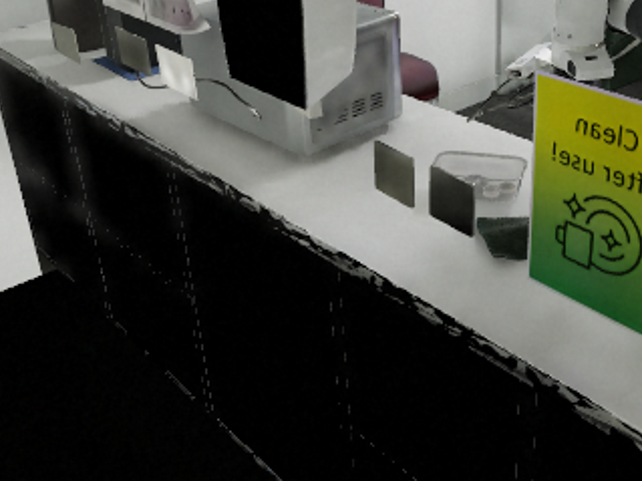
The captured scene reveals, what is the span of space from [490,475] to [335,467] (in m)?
0.522

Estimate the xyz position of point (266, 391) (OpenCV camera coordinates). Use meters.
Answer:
(-0.122, 0.338, 2.069)

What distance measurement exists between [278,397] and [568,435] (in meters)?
0.870

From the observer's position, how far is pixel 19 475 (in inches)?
96.96

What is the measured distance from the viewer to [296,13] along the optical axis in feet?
4.678

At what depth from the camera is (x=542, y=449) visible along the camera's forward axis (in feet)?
4.386

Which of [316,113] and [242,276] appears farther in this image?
[242,276]

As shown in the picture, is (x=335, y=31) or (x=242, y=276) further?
(x=242, y=276)

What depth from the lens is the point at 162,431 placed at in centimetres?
257.1

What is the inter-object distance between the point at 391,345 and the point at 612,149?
64.2 centimetres

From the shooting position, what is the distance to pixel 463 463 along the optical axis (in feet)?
4.986

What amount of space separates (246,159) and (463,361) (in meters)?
0.747

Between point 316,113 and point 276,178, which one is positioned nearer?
point 316,113

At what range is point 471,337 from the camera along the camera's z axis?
1.372 meters

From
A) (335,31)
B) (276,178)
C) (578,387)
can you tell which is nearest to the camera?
(578,387)

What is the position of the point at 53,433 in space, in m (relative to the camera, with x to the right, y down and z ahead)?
(-0.753, 0.542, 2.597)

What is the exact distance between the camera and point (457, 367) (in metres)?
1.432

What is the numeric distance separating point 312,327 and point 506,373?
0.522m

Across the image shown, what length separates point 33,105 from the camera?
106.79 inches

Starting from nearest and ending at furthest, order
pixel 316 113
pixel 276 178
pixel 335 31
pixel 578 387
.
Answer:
pixel 578 387
pixel 335 31
pixel 316 113
pixel 276 178

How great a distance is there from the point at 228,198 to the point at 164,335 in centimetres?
75.4

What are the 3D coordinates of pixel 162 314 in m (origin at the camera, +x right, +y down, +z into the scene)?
(-0.425, 0.198, 2.452)

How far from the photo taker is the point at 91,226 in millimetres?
2672
